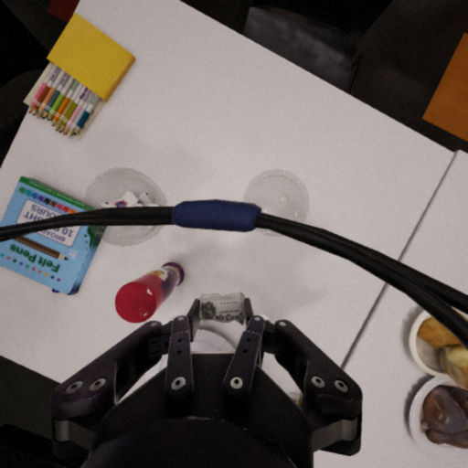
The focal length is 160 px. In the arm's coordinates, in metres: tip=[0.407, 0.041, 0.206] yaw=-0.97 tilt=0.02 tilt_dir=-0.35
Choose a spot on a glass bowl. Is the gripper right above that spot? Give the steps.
Glass bowl: at (104, 188)
Spot straight below the gripper: (226, 271)
Error right in the image ≈ -0.202 m
Error up in the image ≈ 0.152 m
Image right, in the arm's axes = (cos(yaw), sin(yaw)) = (cos(-0.97), sin(-0.97)) = (0.565, -0.825)
Image up, in the arm's axes = (-sin(yaw), cos(yaw)) = (0.825, 0.565)
Move = error right × image right + error up × image up = -0.202 × (0.565, -0.825) + 0.152 × (0.825, 0.565) = (0.011, 0.253) m
Goal = tip + move = (0.407, 0.041) + (0.011, 0.253) = (0.418, 0.294) m
Distance to move = √(0.011² + 0.253²) = 0.253 m
Lined up (within 0.02 m)? 0.253 ≥ 0.02, so no
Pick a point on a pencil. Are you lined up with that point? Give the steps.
Pencil: at (89, 92)
Spot straight below the gripper: (226, 271)
Error right in the image ≈ -0.247 m
Error up in the image ≈ 0.331 m
Image right, in the arm's axes = (cos(yaw), sin(yaw)) = (cos(-0.97), sin(-0.97)) = (0.565, -0.825)
Image up, in the arm's axes = (-sin(yaw), cos(yaw)) = (0.825, 0.565)
Move = error right × image right + error up × image up = -0.247 × (0.565, -0.825) + 0.331 × (0.825, 0.565) = (0.134, 0.391) m
Goal = tip + move = (0.407, 0.041) + (0.134, 0.391) = (0.541, 0.432) m
Distance to move = √(0.134² + 0.391²) = 0.413 m
Lined up (within 0.02 m)? 0.413 ≥ 0.02, so no
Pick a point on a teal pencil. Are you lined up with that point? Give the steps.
Teal pencil: at (93, 103)
Spot straight below the gripper: (226, 271)
Error right in the image ≈ -0.240 m
Error up in the image ≈ 0.311 m
Image right, in the arm's axes = (cos(yaw), sin(yaw)) = (cos(-0.97), sin(-0.97)) = (0.565, -0.825)
Image up, in the arm's axes = (-sin(yaw), cos(yaw)) = (0.825, 0.565)
Move = error right × image right + error up × image up = -0.240 × (0.565, -0.825) + 0.311 × (0.825, 0.565) = (0.121, 0.374) m
Goal = tip + move = (0.407, 0.041) + (0.121, 0.374) = (0.528, 0.415) m
Distance to move = √(0.121² + 0.374²) = 0.393 m
Lined up (within 0.02 m)? 0.393 ≥ 0.02, so no
